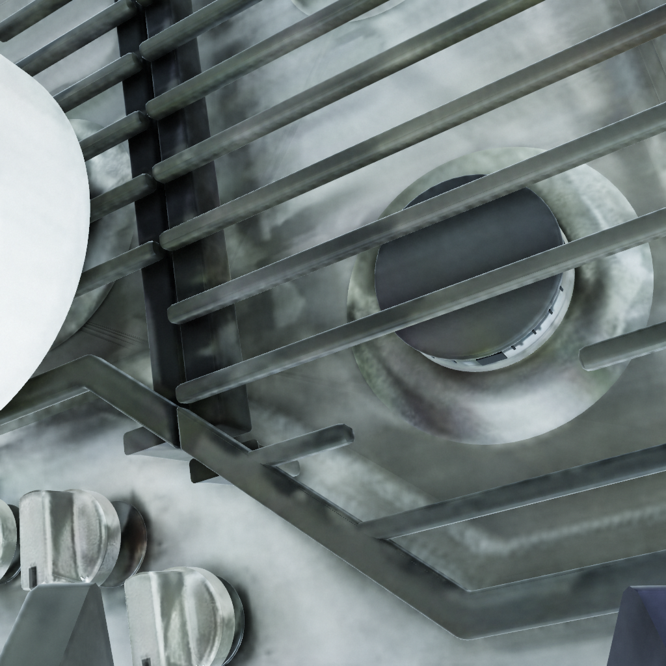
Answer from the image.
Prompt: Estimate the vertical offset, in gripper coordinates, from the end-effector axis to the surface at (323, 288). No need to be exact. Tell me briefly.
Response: Move 7 cm down.

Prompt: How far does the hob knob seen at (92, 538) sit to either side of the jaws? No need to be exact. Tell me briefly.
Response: Probably 10 cm to the left.

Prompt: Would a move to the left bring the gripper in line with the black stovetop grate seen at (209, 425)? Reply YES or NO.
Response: YES

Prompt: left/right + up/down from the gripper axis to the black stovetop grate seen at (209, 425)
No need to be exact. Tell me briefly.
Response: Move 5 cm to the left and 10 cm down.

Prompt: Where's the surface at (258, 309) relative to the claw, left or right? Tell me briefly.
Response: Left, judging by the image.

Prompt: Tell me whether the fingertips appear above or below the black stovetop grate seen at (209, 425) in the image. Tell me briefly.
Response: The fingertips appear below the black stovetop grate seen at (209, 425) in the image.

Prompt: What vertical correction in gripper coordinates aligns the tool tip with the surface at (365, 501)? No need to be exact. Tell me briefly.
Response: Move 13 cm down.

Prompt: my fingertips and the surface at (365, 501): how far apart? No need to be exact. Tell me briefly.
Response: That's about 23 cm.

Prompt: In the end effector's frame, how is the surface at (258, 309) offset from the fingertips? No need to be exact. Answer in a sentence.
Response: Go 4 cm to the left, 9 cm down and 28 cm forward.

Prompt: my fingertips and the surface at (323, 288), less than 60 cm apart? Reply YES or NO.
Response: YES

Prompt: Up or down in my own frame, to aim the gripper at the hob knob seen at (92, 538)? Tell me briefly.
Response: Go down.

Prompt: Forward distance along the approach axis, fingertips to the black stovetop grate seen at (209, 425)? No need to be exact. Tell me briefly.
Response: 19 cm from the fingertips.

